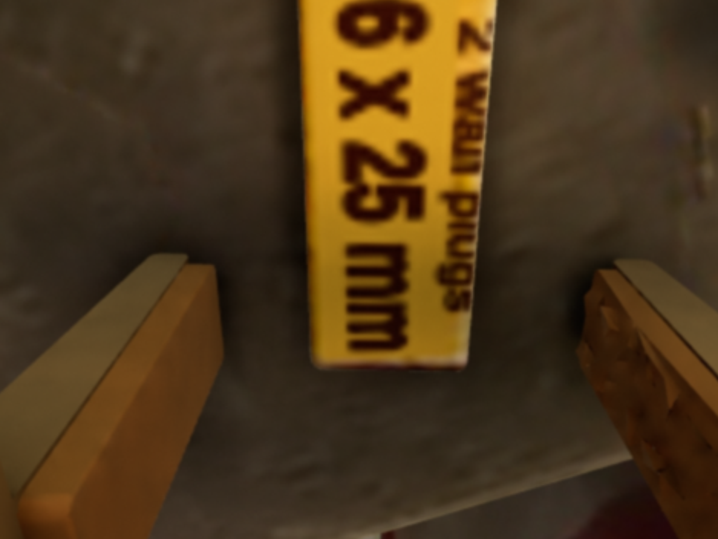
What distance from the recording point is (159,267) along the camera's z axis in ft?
0.21

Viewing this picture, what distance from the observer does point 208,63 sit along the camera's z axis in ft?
0.20

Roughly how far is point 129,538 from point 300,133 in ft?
0.13

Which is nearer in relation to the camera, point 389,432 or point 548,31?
point 548,31

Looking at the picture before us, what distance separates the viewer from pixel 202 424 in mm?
79

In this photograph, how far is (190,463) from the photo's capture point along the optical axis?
82mm

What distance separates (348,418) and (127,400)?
0.131ft

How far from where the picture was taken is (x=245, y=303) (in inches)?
2.82

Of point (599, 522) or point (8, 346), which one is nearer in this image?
point (8, 346)

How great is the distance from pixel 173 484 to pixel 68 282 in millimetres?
32

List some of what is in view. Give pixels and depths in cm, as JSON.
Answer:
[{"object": "small yellow block", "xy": [426, 97], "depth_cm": 5.4}]

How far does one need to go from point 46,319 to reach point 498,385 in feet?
0.19

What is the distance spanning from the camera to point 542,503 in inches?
7.35

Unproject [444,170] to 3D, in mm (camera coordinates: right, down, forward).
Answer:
(8, -9, 56)

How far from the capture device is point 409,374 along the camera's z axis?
2.97 inches

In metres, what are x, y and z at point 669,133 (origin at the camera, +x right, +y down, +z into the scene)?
(0.033, -0.014, 0.062)

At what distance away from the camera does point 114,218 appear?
0.221 feet

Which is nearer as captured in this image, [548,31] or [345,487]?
[548,31]
